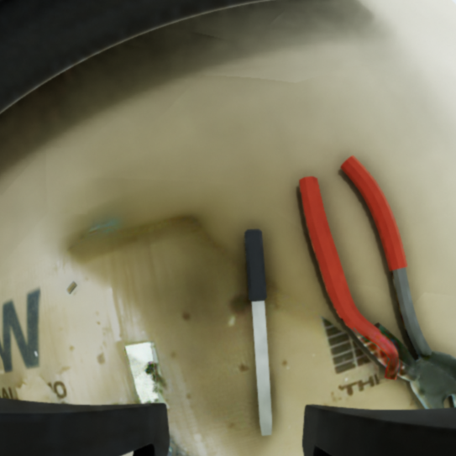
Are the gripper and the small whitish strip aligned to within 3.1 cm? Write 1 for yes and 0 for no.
0
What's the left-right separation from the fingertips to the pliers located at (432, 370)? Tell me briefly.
Close to 10.9 cm to the right.
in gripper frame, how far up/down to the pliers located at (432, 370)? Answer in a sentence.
The gripper should go 1.1 cm down.
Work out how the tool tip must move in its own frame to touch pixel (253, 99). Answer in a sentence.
It's 0.7 cm to the right, 15.9 cm up and 9.3 cm forward in the gripper's frame.
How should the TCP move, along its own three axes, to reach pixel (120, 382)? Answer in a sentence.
Measured from the fingertips in the gripper's frame, pixel (120, 382) lies 6.9 cm to the left, 1.7 cm down and 7.2 cm forward.
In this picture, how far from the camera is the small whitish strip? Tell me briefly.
Estimated at 14.9 cm.
